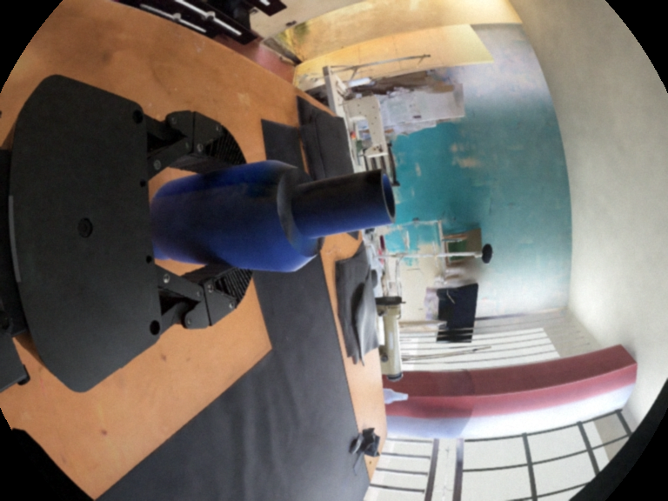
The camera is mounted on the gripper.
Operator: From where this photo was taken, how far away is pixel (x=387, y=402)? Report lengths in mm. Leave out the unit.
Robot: 1149
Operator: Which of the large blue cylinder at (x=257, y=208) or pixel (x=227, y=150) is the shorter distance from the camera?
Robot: large blue cylinder at (x=257, y=208)
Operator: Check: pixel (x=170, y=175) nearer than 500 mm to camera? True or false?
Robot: True.
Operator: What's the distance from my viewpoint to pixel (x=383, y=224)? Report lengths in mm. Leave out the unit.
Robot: 120
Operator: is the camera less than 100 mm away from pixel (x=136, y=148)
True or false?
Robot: True.
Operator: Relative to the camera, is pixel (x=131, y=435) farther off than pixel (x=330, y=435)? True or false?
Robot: False.
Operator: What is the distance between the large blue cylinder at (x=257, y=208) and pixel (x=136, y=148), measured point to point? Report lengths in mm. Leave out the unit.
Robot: 65
